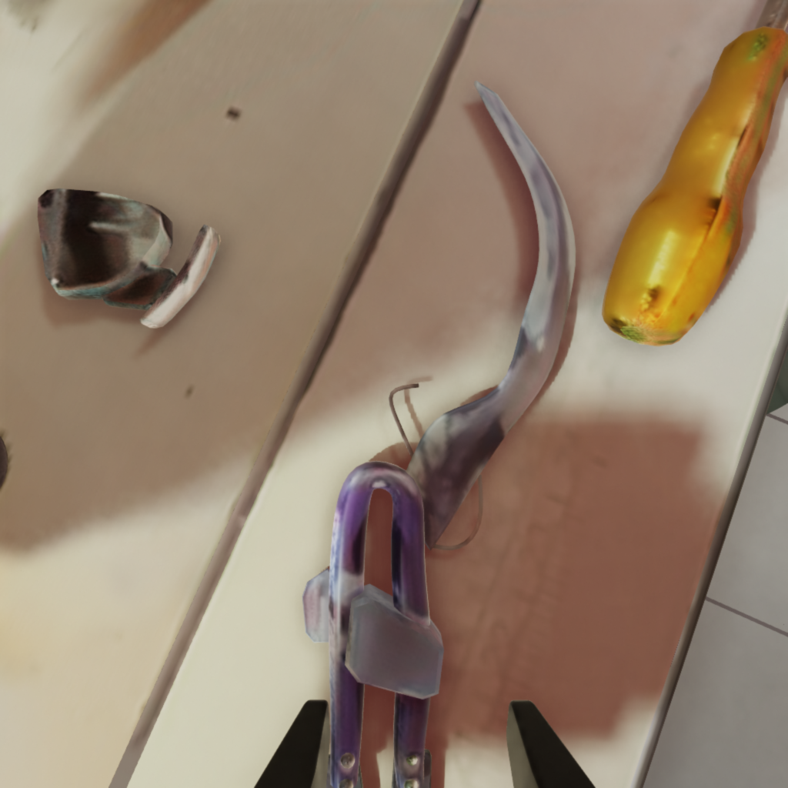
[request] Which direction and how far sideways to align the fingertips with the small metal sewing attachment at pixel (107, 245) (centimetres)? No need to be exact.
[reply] 8cm to the left.
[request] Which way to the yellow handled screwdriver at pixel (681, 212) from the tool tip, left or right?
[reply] Right.
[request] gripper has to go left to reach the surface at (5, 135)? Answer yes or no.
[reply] Yes.
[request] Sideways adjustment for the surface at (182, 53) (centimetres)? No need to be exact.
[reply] 7cm to the left.
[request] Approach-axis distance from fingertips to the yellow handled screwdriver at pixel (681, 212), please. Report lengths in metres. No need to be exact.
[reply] Approx. 0.05m.
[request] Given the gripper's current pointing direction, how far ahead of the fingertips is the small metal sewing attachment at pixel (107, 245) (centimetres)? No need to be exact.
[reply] Approx. 6cm.
